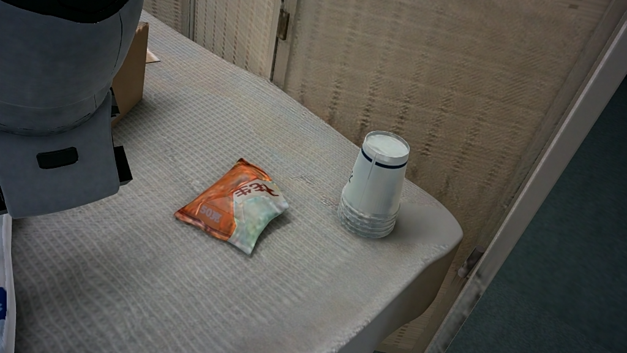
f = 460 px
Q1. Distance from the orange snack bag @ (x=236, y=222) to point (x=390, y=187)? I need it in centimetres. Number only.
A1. 17.8

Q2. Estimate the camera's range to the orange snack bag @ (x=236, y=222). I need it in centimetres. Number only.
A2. 51.2

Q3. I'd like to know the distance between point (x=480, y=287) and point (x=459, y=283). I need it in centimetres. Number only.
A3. 65.8

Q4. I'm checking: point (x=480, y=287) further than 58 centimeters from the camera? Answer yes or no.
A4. no

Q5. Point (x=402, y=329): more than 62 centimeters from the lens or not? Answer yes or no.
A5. yes

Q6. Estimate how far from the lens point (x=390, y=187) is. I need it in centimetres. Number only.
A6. 52.2

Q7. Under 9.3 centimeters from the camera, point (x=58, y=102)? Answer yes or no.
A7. no

